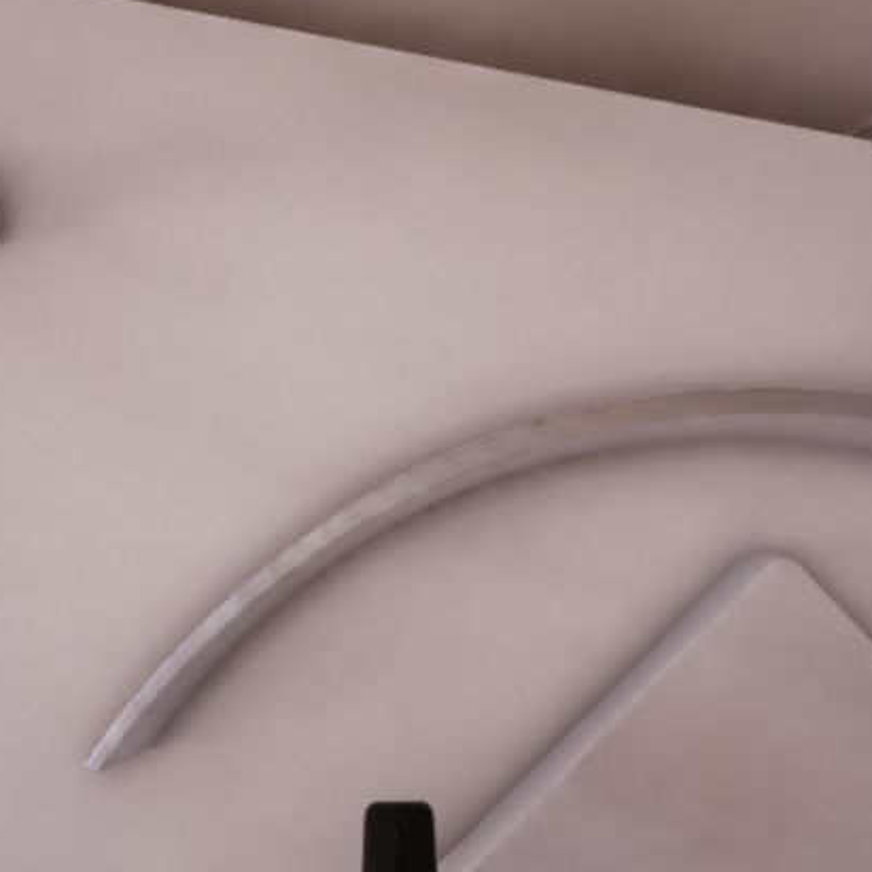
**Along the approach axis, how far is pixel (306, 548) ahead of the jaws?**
Around 1.8 inches

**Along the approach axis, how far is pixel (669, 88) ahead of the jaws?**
Around 6.2 inches

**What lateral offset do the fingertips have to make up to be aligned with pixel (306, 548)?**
Left by 0.9 inches

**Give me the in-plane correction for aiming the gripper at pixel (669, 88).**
Right by 4.2 inches; up by 6.7 inches

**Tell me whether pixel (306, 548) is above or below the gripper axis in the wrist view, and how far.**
Up by 1.3 inches

